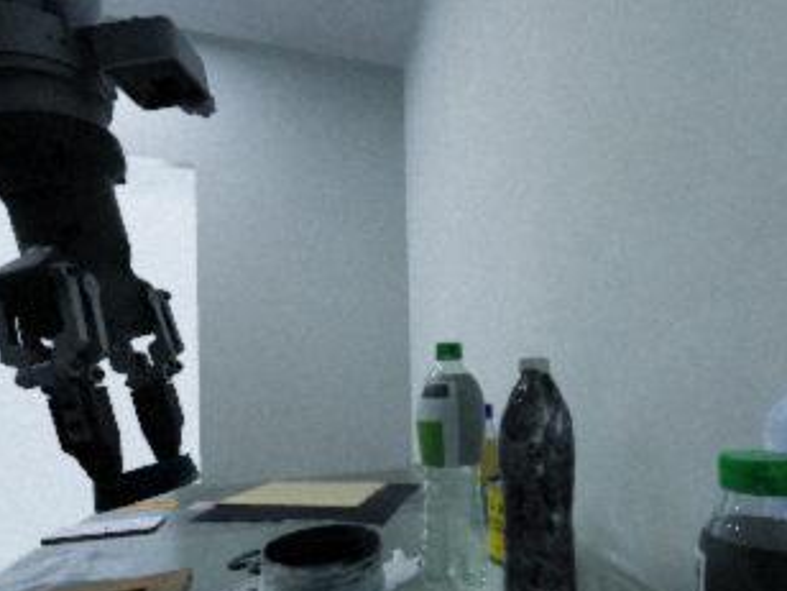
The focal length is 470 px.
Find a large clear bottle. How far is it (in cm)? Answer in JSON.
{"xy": [450, 546], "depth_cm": 53.2}
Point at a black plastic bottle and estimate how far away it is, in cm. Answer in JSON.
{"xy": [527, 571], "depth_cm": 42.6}
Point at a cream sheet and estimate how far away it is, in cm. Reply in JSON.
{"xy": [318, 497], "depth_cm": 94.1}
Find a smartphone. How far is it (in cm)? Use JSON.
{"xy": [98, 528], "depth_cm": 79.9}
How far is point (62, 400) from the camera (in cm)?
22.4
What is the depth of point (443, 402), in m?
0.535
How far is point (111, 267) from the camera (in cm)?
26.5
